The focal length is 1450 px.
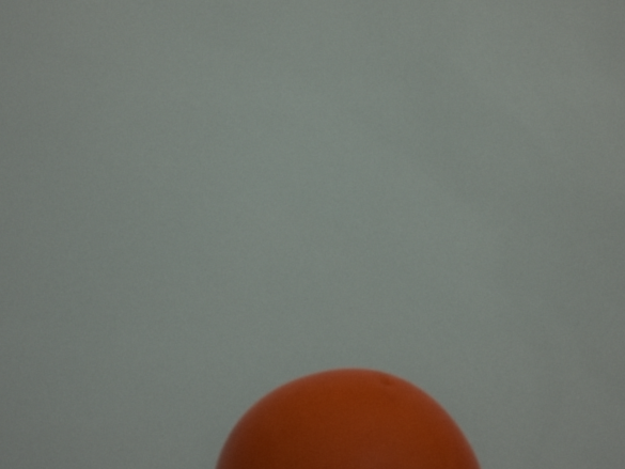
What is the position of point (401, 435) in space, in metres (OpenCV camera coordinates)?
(0.023, 0.052, 0.373)

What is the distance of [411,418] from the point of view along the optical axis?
1.243 ft

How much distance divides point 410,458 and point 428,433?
0.011 metres

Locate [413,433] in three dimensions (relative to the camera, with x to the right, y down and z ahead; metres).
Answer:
(0.026, 0.051, 0.375)

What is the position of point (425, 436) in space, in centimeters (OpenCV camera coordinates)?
(2.9, 5.2, 37.6)

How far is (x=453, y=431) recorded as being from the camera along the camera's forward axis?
38.7 centimetres

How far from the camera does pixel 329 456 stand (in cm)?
36.7

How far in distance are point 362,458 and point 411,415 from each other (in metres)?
0.021

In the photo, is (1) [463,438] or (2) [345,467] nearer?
(2) [345,467]

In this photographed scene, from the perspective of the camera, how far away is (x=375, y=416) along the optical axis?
0.376 metres

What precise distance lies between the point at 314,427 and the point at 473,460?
0.151 ft

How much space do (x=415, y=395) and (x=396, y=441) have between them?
21mm

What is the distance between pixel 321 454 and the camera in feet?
1.206

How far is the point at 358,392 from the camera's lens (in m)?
0.382

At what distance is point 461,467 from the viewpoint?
14.89 inches

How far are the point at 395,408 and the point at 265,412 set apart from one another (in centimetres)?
3.5

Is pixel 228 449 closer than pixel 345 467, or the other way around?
pixel 345 467

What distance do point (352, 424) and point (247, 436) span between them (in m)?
0.029

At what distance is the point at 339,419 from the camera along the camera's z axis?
37.4 cm

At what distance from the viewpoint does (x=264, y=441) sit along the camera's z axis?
0.376 metres
